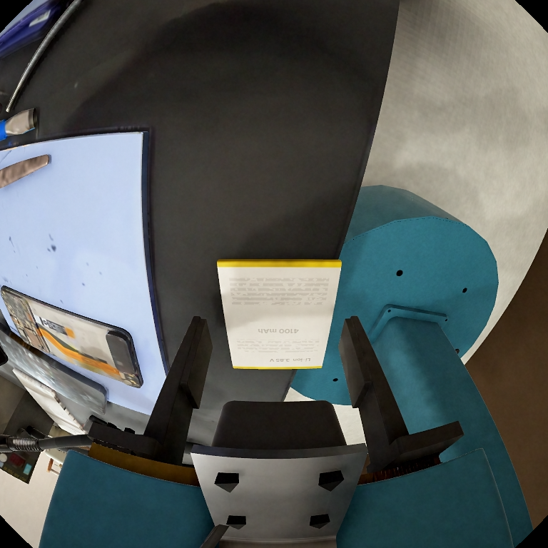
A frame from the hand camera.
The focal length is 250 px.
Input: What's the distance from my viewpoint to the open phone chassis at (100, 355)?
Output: 155 mm
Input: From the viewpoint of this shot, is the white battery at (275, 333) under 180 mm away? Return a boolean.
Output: true
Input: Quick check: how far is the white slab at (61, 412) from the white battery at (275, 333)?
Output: 403 mm
